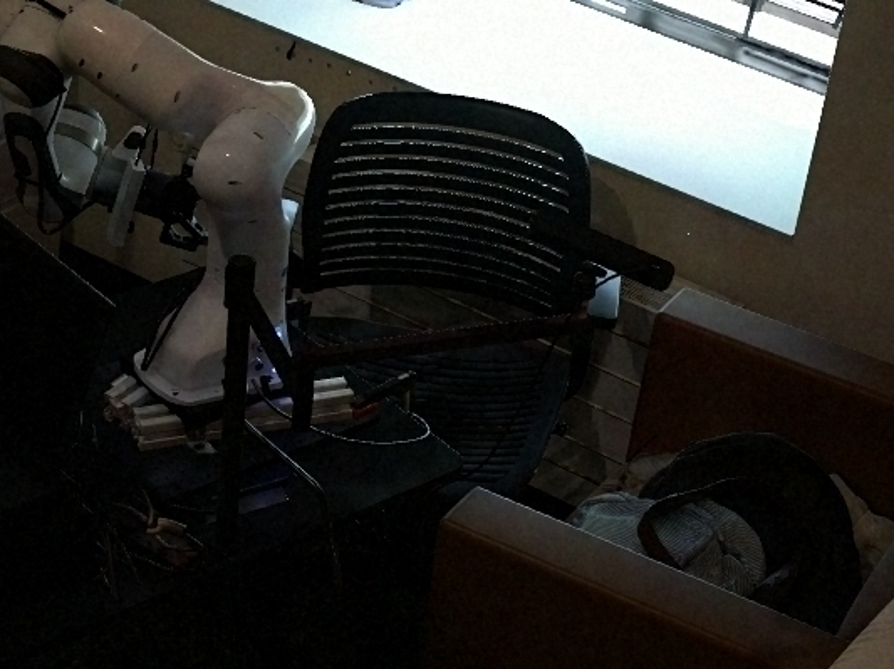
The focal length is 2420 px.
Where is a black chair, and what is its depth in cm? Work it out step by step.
Pixel: (441, 113)
Endpoints: (305, 192), (590, 211)
Span in pixels = √((590 - 305)² + (211 - 192)²) = 286 px
Physical span ≈ 45.9 cm
Distance from the camera = focal length × physical span / span in pixels = 2420 × 45.9 / 286 = 388.4 cm
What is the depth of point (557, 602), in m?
3.27
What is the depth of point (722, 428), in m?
3.84
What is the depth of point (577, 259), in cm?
390.4
